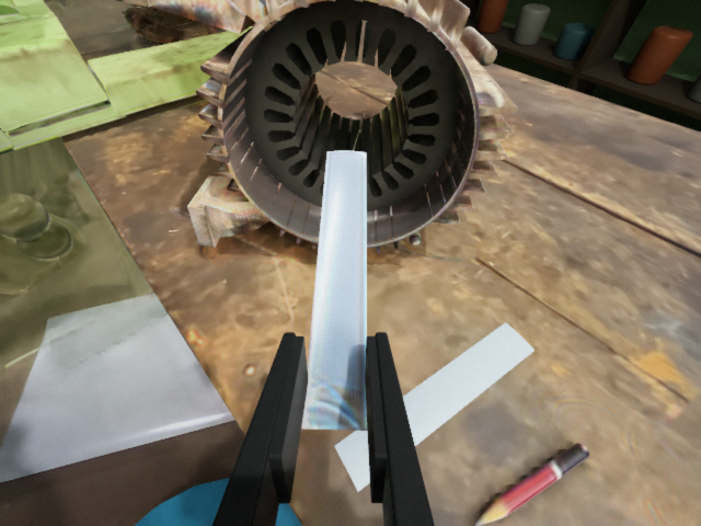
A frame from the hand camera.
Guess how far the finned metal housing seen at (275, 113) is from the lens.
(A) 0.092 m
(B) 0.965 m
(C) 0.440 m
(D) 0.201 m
D
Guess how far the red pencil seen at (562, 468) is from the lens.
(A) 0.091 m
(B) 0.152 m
B
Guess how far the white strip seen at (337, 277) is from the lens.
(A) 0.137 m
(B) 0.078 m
A
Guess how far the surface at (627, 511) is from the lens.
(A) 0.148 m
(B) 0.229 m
A
